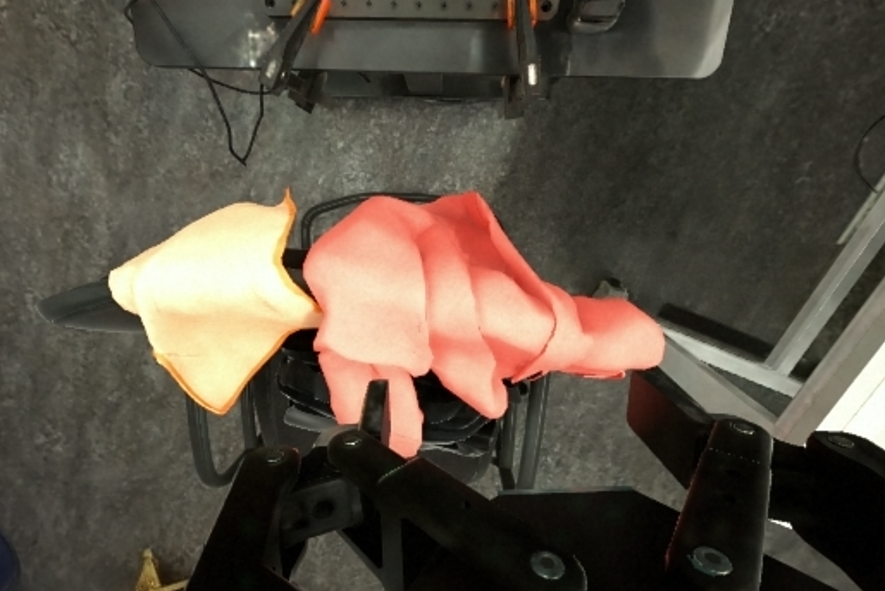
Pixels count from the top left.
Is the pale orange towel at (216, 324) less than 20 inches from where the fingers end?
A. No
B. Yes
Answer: B
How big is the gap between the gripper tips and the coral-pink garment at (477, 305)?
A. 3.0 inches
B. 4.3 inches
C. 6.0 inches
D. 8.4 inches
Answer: C
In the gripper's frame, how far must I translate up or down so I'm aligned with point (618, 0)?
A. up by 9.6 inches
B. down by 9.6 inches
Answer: A
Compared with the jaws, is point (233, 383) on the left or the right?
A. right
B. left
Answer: B
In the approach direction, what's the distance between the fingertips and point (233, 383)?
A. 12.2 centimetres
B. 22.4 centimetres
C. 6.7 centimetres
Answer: B
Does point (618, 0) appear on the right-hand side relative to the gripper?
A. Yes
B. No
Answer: A
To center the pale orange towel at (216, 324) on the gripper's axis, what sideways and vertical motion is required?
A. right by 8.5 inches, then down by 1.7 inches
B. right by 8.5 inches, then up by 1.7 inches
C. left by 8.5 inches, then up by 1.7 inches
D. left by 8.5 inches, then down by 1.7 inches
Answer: D
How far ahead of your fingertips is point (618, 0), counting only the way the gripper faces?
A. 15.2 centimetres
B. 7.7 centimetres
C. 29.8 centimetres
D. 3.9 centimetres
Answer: C
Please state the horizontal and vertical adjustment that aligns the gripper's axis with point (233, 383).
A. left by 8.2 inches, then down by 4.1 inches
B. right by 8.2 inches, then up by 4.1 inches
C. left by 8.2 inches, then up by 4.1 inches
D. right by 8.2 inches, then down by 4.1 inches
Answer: A
